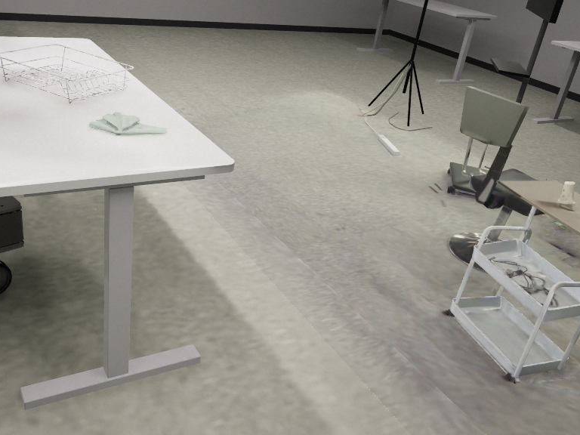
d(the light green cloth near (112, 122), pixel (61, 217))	3.7 feet.
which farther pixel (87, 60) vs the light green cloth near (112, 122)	Pixel (87, 60).
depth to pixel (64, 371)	6.2 feet.
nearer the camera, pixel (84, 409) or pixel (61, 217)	Pixel (84, 409).
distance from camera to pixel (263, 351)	7.0 feet.
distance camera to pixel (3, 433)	5.4 feet.
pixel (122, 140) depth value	5.7 feet.
